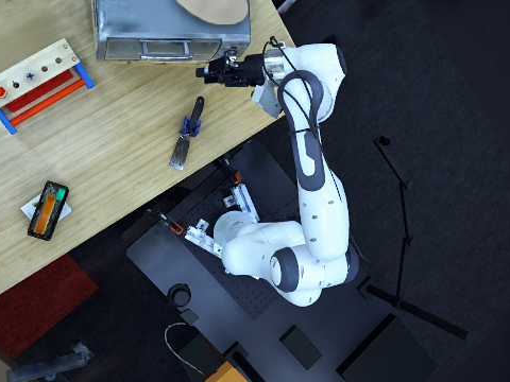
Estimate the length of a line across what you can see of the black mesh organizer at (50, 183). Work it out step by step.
Physical size ≈ 15.8 cm
Edge pixels: (37, 238), (58, 183)
Size in the image = √((58 − 37)² + (238 − 183)²) = 59 px
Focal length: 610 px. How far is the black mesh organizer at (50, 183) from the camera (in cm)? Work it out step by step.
Depth = focal length × physical size ÷ size in the image = 610 × 15.8 ÷ 59 = 163.4 cm
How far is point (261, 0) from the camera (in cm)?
188.9
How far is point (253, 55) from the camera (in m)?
1.428
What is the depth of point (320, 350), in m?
2.293
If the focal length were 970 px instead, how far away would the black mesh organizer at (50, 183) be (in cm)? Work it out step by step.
Depth = focal length × physical size ÷ size in the image = 970 × 15.8 ÷ 59 = 259.8 cm
